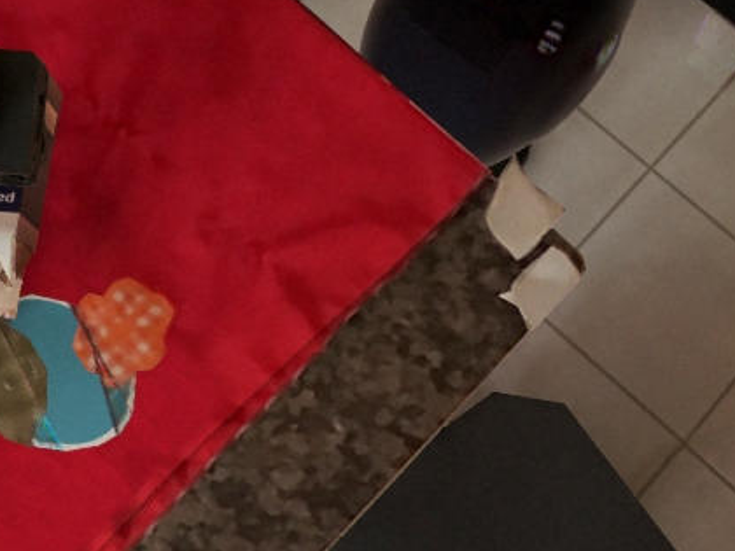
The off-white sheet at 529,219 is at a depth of 62.1 cm.
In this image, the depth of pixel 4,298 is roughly 56.6 cm.
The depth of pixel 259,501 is 57.2 cm.
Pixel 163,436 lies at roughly 57.8 cm from the camera.
